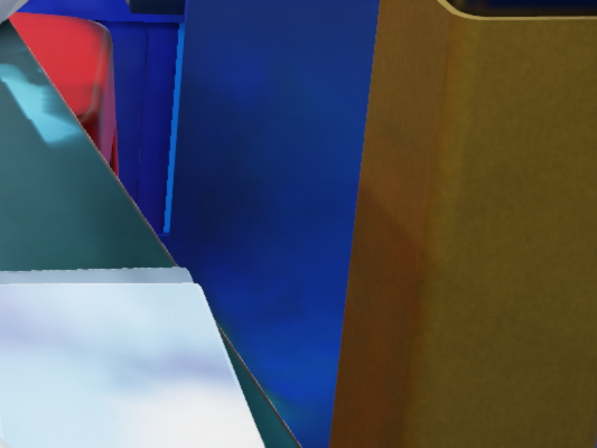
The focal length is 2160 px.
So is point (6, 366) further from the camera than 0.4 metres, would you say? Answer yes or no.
yes
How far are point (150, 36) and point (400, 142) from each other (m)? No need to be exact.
Somewhere around 1.3 metres.
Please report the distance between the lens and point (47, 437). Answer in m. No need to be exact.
Its depth is about 0.8 metres.
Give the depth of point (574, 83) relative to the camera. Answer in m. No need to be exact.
It's about 1.5 metres away.
